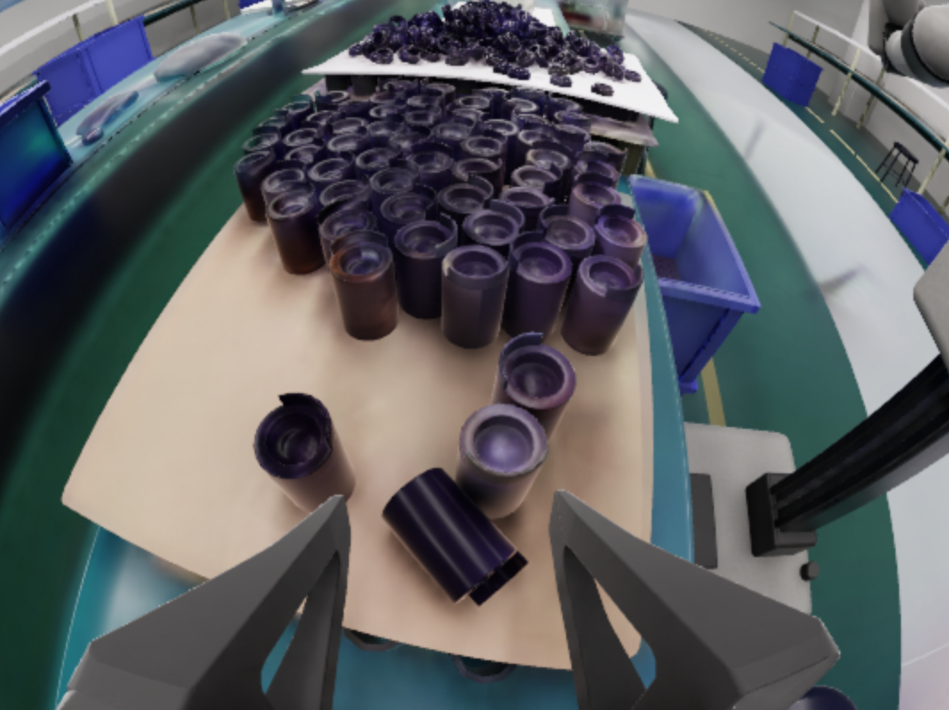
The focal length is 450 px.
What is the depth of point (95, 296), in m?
0.353
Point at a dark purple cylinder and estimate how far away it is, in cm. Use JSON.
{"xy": [481, 306], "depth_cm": 19.6}
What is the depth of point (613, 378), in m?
0.214
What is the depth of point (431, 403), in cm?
20.7
